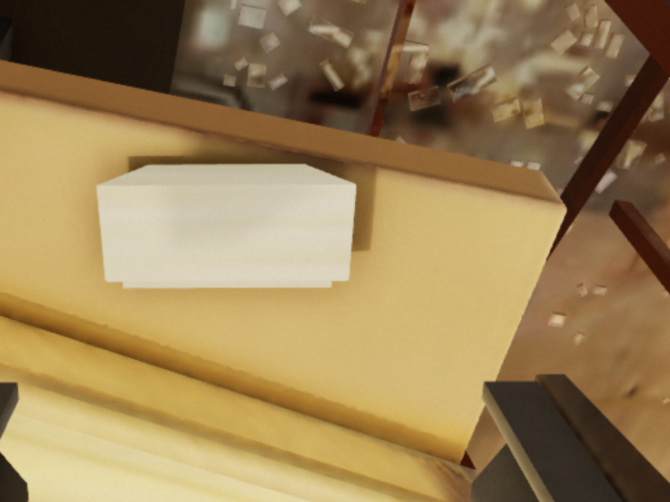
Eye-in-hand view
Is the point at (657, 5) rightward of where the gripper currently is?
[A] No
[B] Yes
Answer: [B]
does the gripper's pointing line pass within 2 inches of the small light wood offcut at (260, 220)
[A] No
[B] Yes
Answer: [B]
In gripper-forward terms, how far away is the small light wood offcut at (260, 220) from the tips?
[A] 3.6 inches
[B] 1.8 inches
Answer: [B]
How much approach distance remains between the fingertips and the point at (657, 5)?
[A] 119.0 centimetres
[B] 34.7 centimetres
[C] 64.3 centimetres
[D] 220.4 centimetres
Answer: [B]
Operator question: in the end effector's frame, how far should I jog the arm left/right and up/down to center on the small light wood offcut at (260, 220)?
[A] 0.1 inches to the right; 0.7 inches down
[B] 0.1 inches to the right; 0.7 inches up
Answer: [B]
